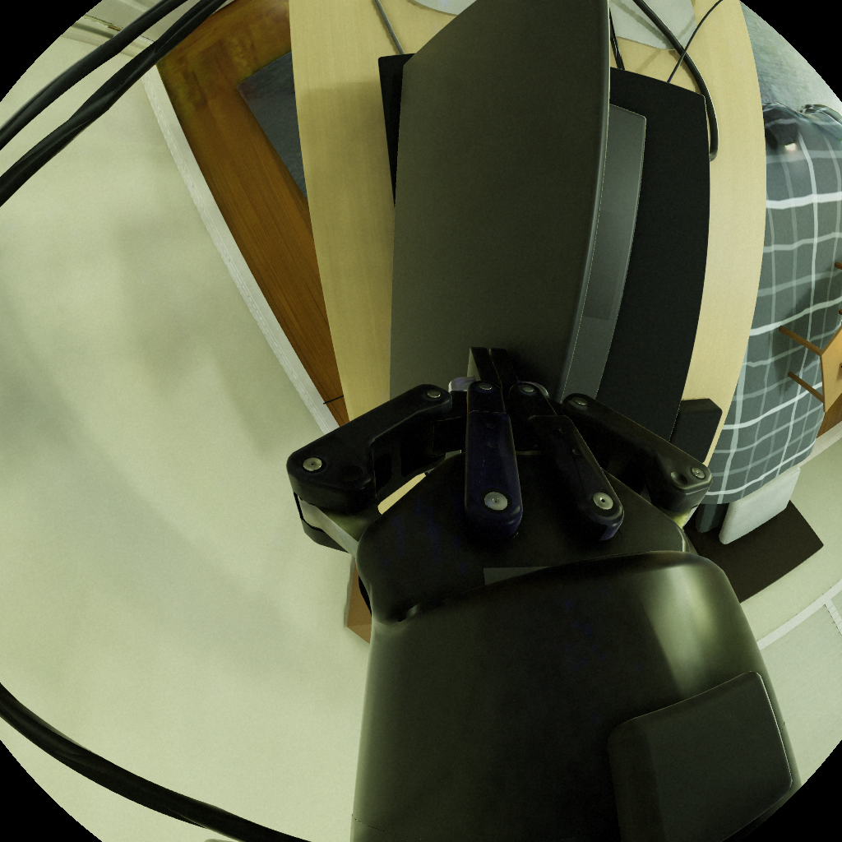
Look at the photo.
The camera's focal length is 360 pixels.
The spot at pixel x=423, y=135 lies roughly 0.180 m from the fingertips.
The spot at pixel x=527, y=33 lies roughly 0.163 m from the fingertips.
The spot at pixel x=668, y=308 lies roughly 0.321 m from the fingertips.
